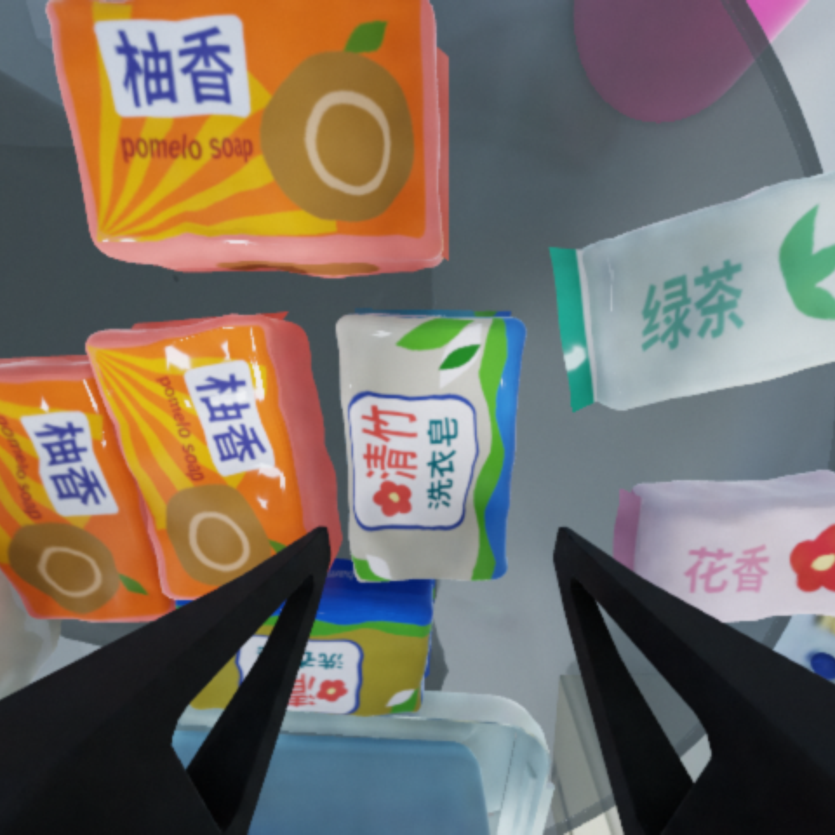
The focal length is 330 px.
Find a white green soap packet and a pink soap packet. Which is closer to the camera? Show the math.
White green soap packet: at (766, 300), depth ≈ 11.0 cm
Pink soap packet: at (674, 538), depth ≈ 13.5 cm
Depths: 11.0 < 13.5
Closer: white green soap packet
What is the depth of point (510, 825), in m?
0.219
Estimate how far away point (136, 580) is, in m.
0.132
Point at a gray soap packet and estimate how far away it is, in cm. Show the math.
Position in the image: (406, 517)
Endpoints: (431, 309), (431, 579)
Size in pixels = 579 - 309 = 270 px
Physical size ≈ 10.5 cm
Depth = focal length · physical size / size in pixels = 330 · 10.5 / 270 = 12.8 cm
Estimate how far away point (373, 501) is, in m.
0.127
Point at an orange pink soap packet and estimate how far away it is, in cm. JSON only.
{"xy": [20, 416], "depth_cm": 11.5}
